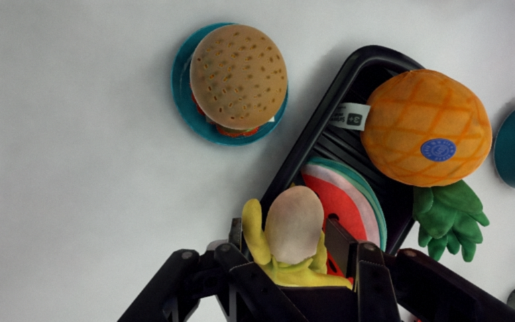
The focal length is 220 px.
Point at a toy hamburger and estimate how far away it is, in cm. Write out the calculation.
Position in the image: (233, 98)
Edge pixels: (238, 24), (238, 135)
Apparent span = 135 − 24 = 111 px
Actual span ≈ 7.1 cm
Depth = focal length × actual span ÷ apparent span = 220 × 7.1 ÷ 111 = 14.1 cm
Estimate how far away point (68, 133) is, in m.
0.173
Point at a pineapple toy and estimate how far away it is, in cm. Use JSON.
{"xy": [399, 119], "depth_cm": 15.6}
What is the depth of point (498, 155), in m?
0.261
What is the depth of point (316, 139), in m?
0.184
